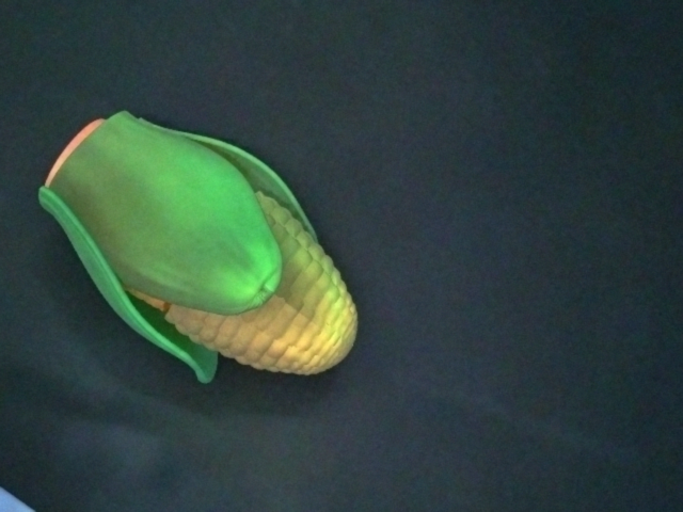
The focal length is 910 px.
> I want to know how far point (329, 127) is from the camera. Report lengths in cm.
25.1 centimeters.
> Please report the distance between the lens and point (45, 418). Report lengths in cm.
20.6 centimeters.
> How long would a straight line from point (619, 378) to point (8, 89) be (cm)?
17.7 centimeters.
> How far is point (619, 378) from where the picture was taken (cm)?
23.9 centimeters.
